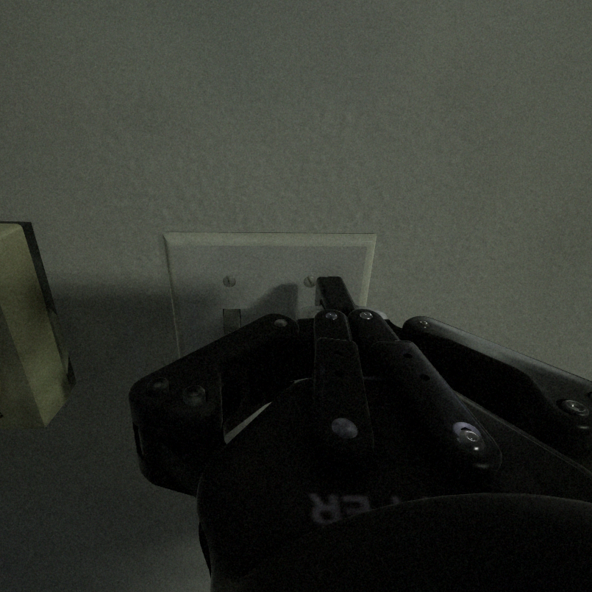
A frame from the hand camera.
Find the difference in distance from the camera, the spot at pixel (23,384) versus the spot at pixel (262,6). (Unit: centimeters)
Depth difference is 3.5cm.
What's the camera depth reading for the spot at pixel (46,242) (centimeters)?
Looks like 18.7cm.
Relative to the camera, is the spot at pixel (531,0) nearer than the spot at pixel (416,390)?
No
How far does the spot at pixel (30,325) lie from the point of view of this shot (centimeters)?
Roughly 18.2cm.
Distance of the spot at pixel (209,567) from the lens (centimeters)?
Somewhere near 7.0cm.
